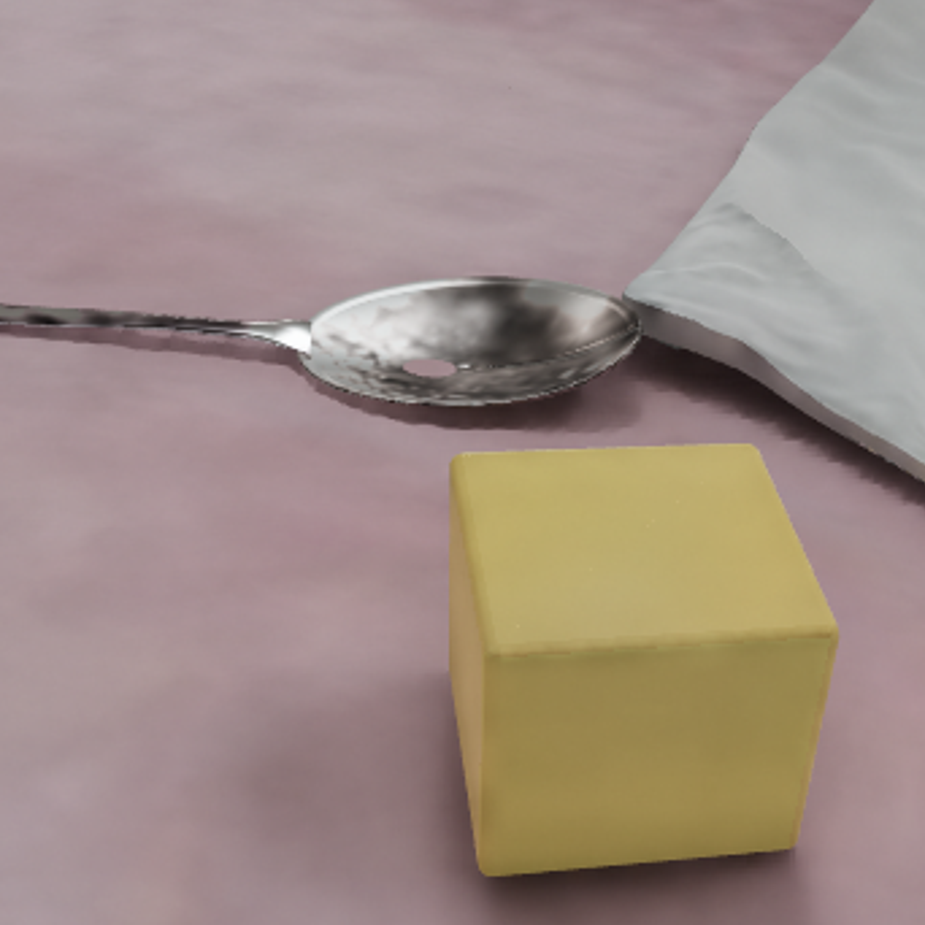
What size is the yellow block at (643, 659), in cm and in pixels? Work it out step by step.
Physical size ≈ 4.6 cm
Opposite edges: (636, 446), (651, 862)
Apparent size = √((651 - 636)² + (862 - 446)²) = 416 px
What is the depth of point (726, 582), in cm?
15.8
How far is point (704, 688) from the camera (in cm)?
15.5
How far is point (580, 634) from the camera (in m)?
0.150
